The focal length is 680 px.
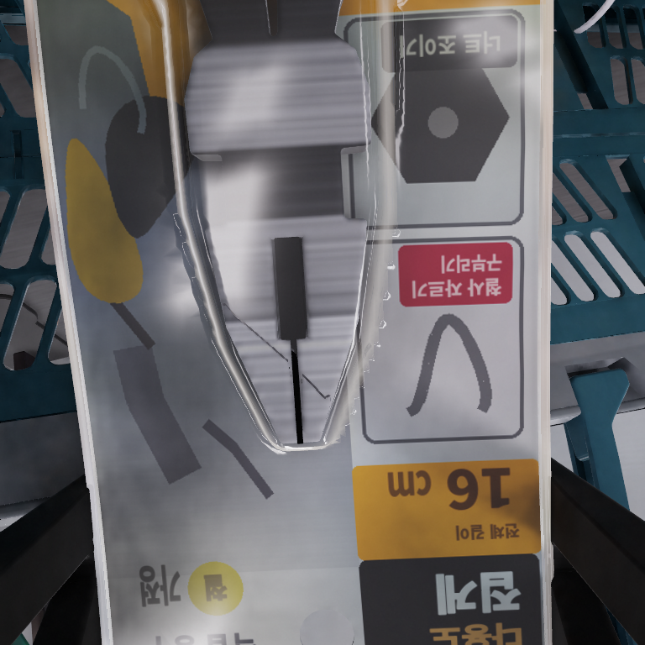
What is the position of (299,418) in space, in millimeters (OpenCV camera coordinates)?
(-3, 13, 90)

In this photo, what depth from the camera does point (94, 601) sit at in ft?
0.344

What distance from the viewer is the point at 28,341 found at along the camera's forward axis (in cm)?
40.4

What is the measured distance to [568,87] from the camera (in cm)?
21.2

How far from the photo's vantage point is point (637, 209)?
0.667ft

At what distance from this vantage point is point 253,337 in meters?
0.089

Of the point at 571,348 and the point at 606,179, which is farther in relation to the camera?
the point at 606,179

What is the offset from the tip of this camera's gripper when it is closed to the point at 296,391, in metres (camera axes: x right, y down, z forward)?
(-0.003, -0.019, -0.028)

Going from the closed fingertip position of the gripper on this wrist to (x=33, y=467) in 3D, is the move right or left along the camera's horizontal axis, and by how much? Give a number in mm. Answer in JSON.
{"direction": "left", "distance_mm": 55}

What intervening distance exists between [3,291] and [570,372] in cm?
28.7

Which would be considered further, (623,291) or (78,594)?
(623,291)

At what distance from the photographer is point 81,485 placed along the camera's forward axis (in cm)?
10.5

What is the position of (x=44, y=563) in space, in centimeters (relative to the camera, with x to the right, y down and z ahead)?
(-3.6, 3.1, 8.9)

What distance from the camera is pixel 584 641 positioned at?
97mm

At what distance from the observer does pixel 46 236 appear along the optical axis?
0.153 metres

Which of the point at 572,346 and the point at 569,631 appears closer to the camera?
the point at 569,631

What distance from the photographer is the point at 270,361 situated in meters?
0.089

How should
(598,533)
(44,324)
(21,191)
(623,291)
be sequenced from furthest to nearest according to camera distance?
(44,324) → (623,291) → (21,191) → (598,533)

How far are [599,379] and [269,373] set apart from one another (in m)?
0.110

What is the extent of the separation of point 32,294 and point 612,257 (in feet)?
1.127

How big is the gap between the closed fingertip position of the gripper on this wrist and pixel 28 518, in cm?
4.6

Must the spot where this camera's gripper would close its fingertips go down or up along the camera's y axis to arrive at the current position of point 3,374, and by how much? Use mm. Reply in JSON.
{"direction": "up", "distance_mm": 18}

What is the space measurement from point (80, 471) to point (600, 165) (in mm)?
164

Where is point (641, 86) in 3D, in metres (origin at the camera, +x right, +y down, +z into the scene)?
(0.145, -0.107, 0.312)

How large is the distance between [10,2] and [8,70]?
1.64 inches

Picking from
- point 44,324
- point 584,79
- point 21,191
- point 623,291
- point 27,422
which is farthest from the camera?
point 44,324

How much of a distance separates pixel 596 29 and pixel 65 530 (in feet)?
0.779
